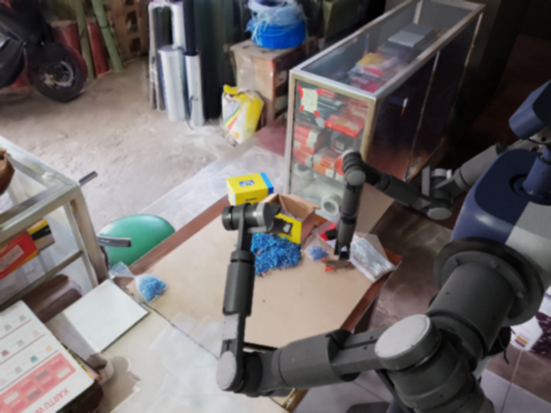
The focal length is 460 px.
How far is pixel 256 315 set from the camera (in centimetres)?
133.2

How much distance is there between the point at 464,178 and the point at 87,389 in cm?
111.2

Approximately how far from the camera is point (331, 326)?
1.311 metres

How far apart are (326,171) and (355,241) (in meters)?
0.593

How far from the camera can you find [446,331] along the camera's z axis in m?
0.653

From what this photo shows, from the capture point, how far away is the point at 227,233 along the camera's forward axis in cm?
158.5

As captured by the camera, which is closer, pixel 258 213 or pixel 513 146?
pixel 258 213

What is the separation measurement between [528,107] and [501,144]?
22.34 inches

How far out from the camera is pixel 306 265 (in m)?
1.485

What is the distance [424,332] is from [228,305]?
0.411 metres

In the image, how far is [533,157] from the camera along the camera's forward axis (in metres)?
0.885

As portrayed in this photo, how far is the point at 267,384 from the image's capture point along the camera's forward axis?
846mm

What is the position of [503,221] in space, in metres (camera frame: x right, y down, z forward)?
(0.369, 0.024, 0.740)

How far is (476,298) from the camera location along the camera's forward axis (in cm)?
68.8

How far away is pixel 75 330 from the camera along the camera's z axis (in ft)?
4.149

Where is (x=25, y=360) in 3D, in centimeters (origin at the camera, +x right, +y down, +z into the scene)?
(-59.5, 36.5, 108.6)

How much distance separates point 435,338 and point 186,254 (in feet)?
3.385

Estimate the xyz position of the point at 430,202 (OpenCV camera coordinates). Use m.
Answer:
(0.452, -0.011, 1.335)

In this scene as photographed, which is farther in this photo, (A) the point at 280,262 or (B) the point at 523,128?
(A) the point at 280,262

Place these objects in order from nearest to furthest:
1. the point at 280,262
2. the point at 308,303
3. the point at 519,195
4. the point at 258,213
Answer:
the point at 519,195, the point at 258,213, the point at 308,303, the point at 280,262

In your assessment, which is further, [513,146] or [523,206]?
[513,146]

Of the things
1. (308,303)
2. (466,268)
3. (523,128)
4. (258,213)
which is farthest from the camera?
(308,303)

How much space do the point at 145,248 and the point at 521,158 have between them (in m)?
1.457
